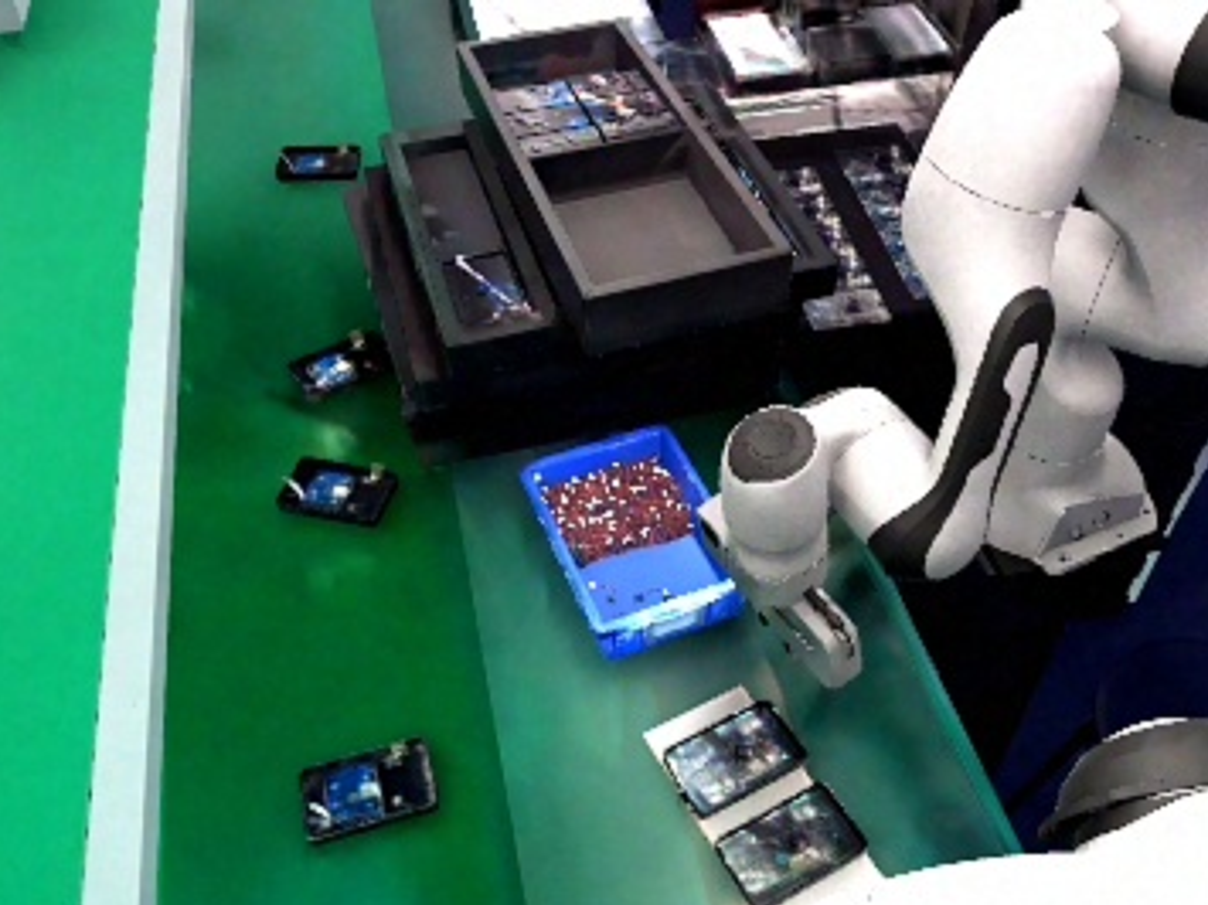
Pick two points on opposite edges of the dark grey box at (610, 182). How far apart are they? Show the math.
Real size ~ 23.3 cm
Edge pixels: (524, 223), (708, 136)
Apparent size = sqrt((708 - 524)**2 + (223 - 136)**2) = 204 px
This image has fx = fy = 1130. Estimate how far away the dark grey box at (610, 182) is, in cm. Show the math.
Distance from the camera = focal length * real size / apparent size = 1130 * 23.3 / 204 = 129.1 cm
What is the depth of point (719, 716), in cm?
112.7
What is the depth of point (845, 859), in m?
1.028
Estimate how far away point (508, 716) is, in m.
1.126
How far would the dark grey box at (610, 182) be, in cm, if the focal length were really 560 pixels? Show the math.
Distance from the camera = focal length * real size / apparent size = 560 * 23.3 / 204 = 64.0 cm
